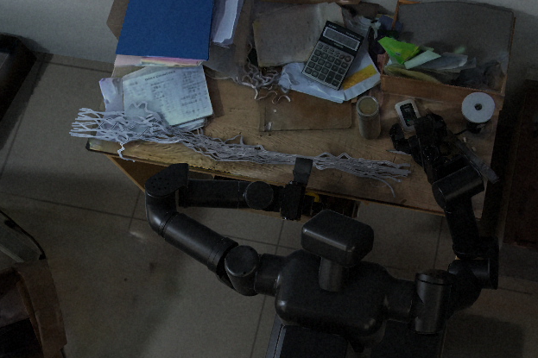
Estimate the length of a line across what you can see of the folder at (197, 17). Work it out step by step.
Physical span ≈ 34.0 cm
Endpoints: (124, 17), (239, 17)
Span in pixels = 239 - 124 = 115 px
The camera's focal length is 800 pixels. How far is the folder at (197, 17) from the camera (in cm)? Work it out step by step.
Depth = focal length · physical span / span in pixels = 800 · 34.0 / 115 = 236.5 cm
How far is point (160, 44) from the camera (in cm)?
231.5
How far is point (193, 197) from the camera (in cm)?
207.0
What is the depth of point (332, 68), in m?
2.412
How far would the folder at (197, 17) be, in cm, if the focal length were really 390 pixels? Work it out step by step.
Depth = focal length · physical span / span in pixels = 390 · 34.0 / 115 = 115.3 cm
